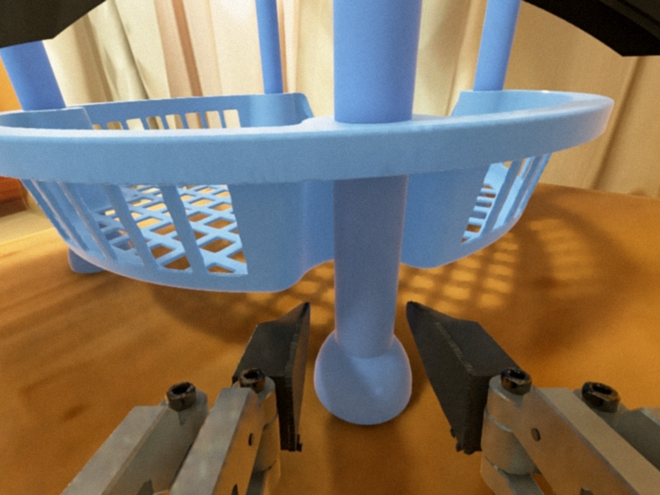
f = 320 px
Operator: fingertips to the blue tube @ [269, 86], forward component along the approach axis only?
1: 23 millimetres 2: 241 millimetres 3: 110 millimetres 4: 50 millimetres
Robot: 2
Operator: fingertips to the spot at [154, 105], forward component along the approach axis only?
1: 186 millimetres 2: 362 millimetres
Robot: 1
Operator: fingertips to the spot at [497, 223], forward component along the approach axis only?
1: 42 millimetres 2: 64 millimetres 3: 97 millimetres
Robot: 1
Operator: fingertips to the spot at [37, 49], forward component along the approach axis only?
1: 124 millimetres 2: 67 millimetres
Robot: 2
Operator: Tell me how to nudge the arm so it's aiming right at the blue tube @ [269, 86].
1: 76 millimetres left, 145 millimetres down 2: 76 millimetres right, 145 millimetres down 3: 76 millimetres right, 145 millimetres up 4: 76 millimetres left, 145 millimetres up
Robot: 4
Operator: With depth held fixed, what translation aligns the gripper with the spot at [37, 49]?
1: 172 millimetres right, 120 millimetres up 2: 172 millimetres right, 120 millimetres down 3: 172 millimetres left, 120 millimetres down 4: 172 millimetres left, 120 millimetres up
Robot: 4
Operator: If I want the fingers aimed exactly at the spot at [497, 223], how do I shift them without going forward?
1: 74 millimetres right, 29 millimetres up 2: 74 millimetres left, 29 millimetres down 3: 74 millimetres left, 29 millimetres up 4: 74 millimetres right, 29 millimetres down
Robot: 1
